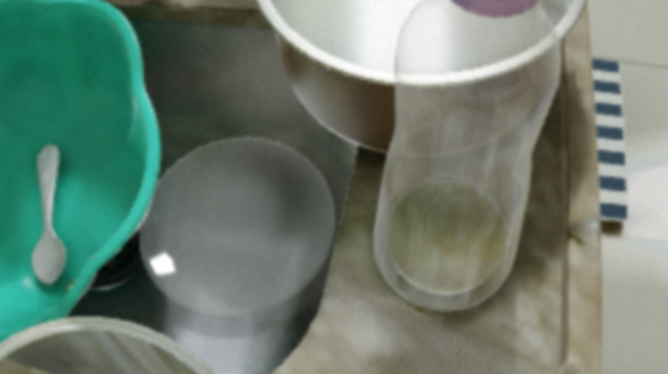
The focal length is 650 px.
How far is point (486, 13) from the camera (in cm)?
16.7
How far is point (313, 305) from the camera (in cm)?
43.6
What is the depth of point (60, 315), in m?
0.351
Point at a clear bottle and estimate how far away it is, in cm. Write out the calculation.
Location: (432, 222)
Edges: (392, 140), (532, 162)
Apparent size = sqrt((532 - 392)^2 + (162 - 140)^2) = 142 px
Real size ≈ 5.1 cm
Depth = focal length * real size / apparent size = 650 * 5.1 / 142 = 23.3 cm
